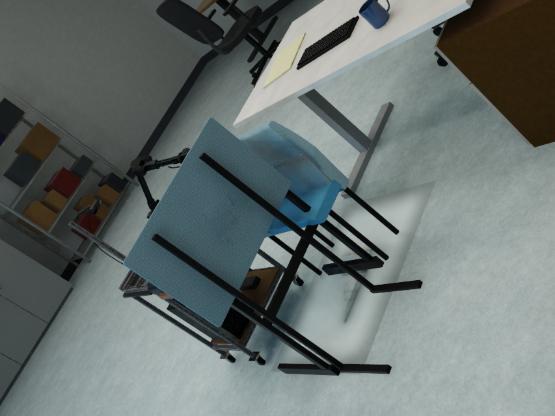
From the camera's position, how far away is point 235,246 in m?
2.619

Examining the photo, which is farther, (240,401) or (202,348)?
(202,348)

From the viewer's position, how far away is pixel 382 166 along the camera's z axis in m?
3.586

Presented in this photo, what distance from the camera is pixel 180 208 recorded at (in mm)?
2520

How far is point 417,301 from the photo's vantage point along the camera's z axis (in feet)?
8.836

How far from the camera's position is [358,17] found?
9.635 feet

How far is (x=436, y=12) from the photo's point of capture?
7.708ft

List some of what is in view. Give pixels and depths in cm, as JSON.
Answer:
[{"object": "computer keyboard", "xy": [345, 28], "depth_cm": 292.4}, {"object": "blue mug", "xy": [373, 15], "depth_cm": 263.5}]

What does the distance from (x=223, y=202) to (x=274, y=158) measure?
1.404 feet

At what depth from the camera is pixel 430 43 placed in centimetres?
403.7

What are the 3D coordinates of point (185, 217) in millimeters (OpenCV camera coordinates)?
(-334, 34, 2524)

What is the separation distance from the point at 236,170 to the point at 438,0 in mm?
960

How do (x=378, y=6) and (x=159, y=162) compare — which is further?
(x=159, y=162)

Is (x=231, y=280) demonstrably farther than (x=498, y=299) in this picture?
Yes

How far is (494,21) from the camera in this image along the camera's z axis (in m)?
2.278

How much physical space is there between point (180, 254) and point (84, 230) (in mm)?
705

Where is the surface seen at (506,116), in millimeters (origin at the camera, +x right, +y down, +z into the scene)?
(870, -347, 2627)

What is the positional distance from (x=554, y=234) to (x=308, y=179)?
102.9 centimetres
